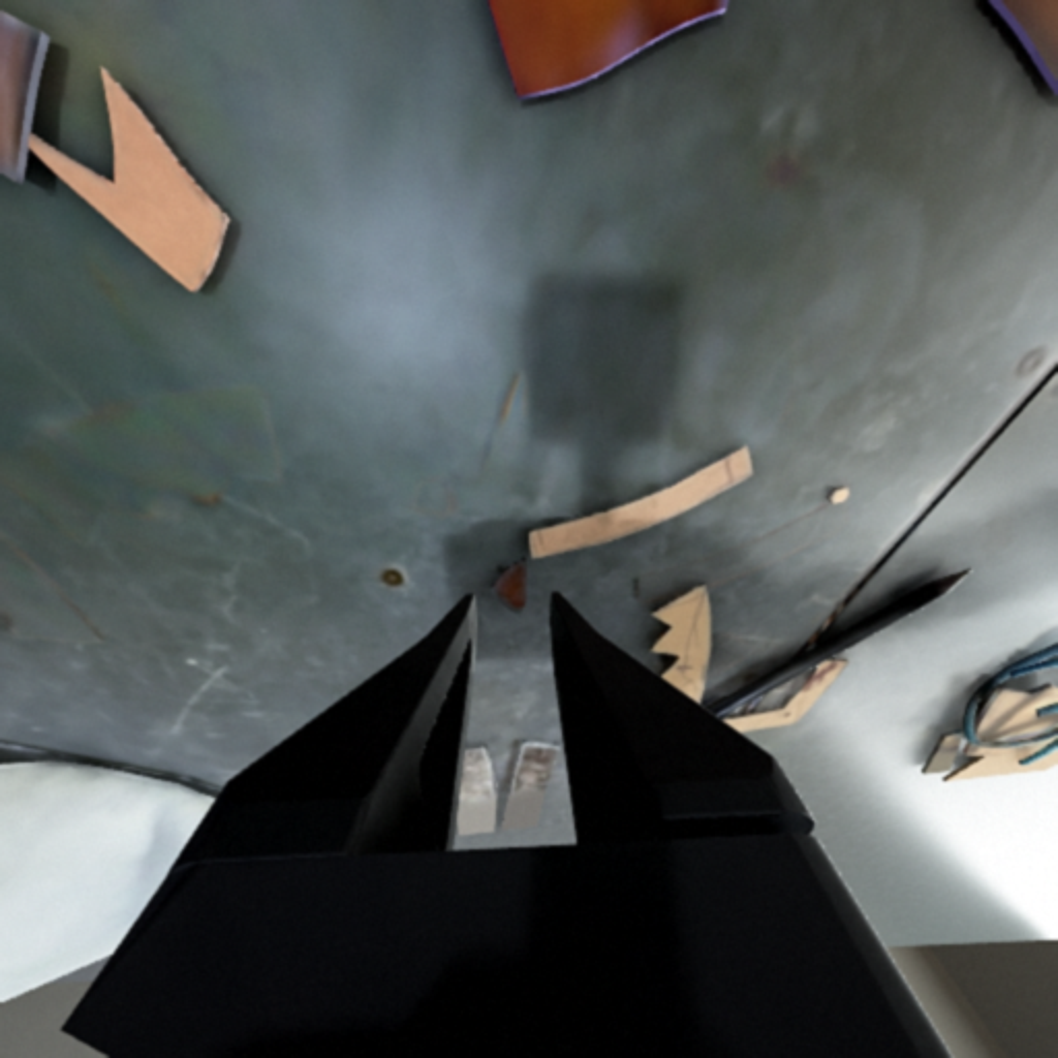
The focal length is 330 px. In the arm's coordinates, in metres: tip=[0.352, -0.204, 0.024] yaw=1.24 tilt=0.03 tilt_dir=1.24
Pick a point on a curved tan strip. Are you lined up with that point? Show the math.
Curved tan strip: pixel (635, 513)
Spot straight below the gripper: (511, 569)
Offset right in the image ~ 0.048 m
Offset up in the image ~ 0.024 m
Image right, in the arm's axes = (cos(yaw), sin(yaw)) = (cos(1.24), sin(1.24)) = (0.325, 0.946)
Image up, in the arm's axes = (-sin(yaw), cos(yaw)) = (-0.946, 0.325)
Move = offset right * image right + offset up * image up = 0.048 * (0.325, 0.946) + 0.024 * (-0.946, 0.325) = (-0.007, 0.053) m
Target = tip + move = (0.352, -0.204) + (-0.007, 0.053) = (0.345, -0.151) m
Length of the move = sqrt((-0.007)**2 + 0.053**2) = 0.053 m
Lined up (within 0.02 m)? 0.053 >= 0.02, so no
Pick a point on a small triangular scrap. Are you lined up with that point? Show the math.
Small triangular scrap: pixel (517, 594)
Spot straight below the gripper: (511, 569)
Offset right in the image ~ 0.002 m
Offset up in the image ~ -0.013 m
Image right, in the arm's axes = (cos(yaw), sin(yaw)) = (cos(1.24), sin(1.24)) = (0.325, 0.946)
Image up, in the arm's axes = (-sin(yaw), cos(yaw)) = (-0.946, 0.325)
Move = offset right * image right + offset up * image up = 0.002 * (0.325, 0.946) + (-0.013) * (-0.946, 0.325) = (0.013, -0.002) m
Target = tip + move = (0.352, -0.204) + (0.013, -0.002) = (0.365, -0.206) m
Length of the move = sqrt(0.013**2 + (-0.002)**2) = 0.013 m
Lined up (within 0.02 m)? 0.013 < 0.02, so yes
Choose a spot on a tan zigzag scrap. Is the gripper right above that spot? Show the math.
Tan zigzag scrap: pixel (685, 625)
Spot straight below the gripper: (511, 569)
Offset right in the image ~ 0.081 m
Offset up in the image ~ -0.035 m
Image right, in the arm's axes = (cos(yaw), sin(yaw)) = (cos(1.24), sin(1.24)) = (0.325, 0.946)
Image up, in the arm's axes = (-sin(yaw), cos(yaw)) = (-0.946, 0.325)
Move = offset right * image right + offset up * image up = 0.081 * (0.325, 0.946) + (-0.035) * (-0.946, 0.325) = (0.059, 0.065) m
Target = tip + move = (0.352, -0.204) + (0.059, 0.065) = (0.411, -0.139) m
Length of the move = sqrt(0.059**2 + 0.065**2) = 0.088 m
Lined up (within 0.02 m)? 0.088 >= 0.02, so no
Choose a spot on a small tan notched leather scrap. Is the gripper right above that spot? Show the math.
Small tan notched leather scrap: pixel (158, 187)
Spot straight below the gripper: (511, 569)
Offset right in the image ~ -0.078 m
Offset up in the image ~ 0.111 m
Image right, in the arm's axes = (cos(yaw), sin(yaw)) = (cos(1.24), sin(1.24)) = (0.325, 0.946)
Image up, in the arm's axes = (-sin(yaw), cos(yaw)) = (-0.946, 0.325)
Move = offset right * image right + offset up * image up = -0.078 * (0.325, 0.946) + 0.111 * (-0.946, 0.325) = (-0.130, -0.038) m
Target = tip + move = (0.352, -0.204) + (-0.130, -0.038) = (0.222, -0.242) m
Length of the move = sqrt((-0.130)**2 + (-0.038)**2) = 0.135 m
Lined up (within 0.02 m)? 0.135 >= 0.02, so no
